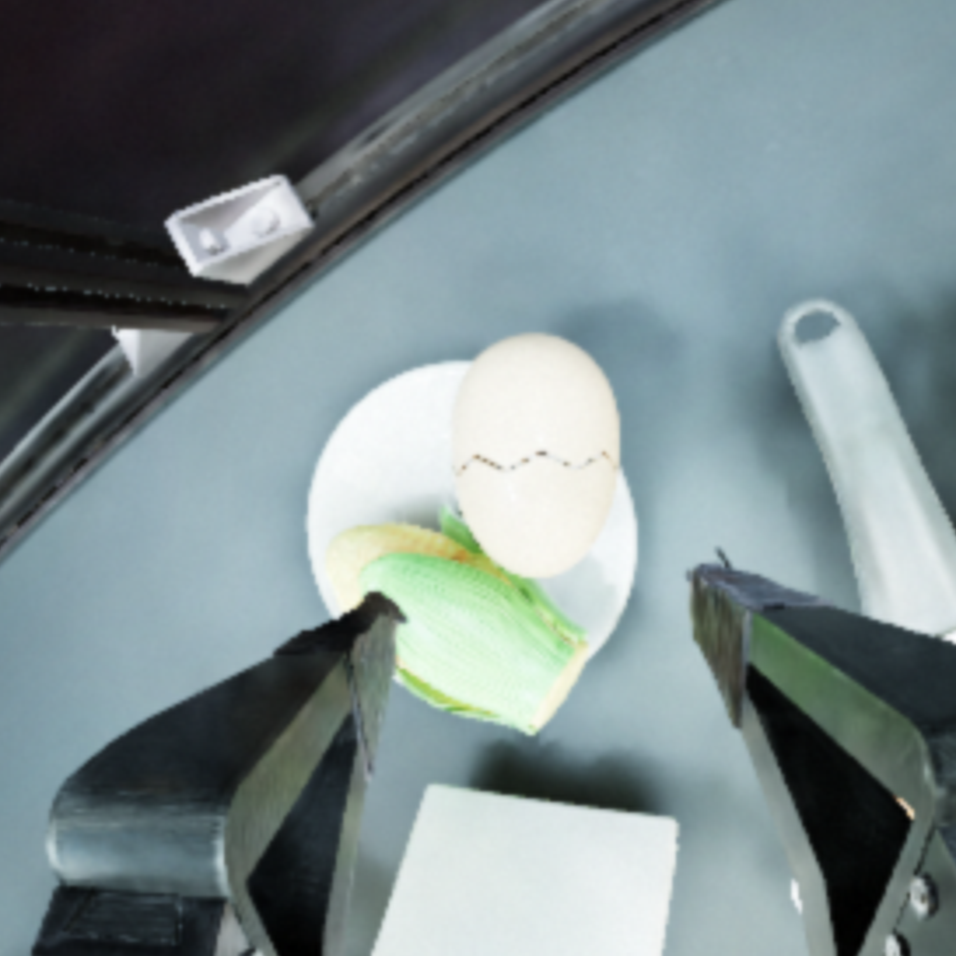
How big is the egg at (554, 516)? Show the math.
Physical span: about 3.5 cm
Endpoints: (463, 516), (609, 516)
Span in the image = 609 - 463 = 146 px
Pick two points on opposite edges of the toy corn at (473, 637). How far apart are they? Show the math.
Physical span: about 5.6 cm
Endpoints: (364, 566), (552, 688)
Span in the image = sqrt((552 - 364)^2 + (688 - 566)^2) = 224 px
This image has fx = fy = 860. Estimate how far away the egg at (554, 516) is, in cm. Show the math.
Distance = focal length * physical span / span in the image = 860 * 3.5 / 146 = 20.6 cm
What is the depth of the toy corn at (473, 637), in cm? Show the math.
Distance = focal length * physical span / span in the image = 860 * 5.6 / 224 = 21.5 cm
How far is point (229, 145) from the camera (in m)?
0.199
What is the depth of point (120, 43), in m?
0.140
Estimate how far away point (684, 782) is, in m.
0.252
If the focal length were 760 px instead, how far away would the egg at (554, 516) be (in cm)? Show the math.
Distance = focal length * physical span / span in the image = 760 * 3.5 / 146 = 18.2 cm
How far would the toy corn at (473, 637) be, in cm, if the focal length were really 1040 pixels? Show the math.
Distance = focal length * physical span / span in the image = 1040 * 5.6 / 224 = 26.0 cm
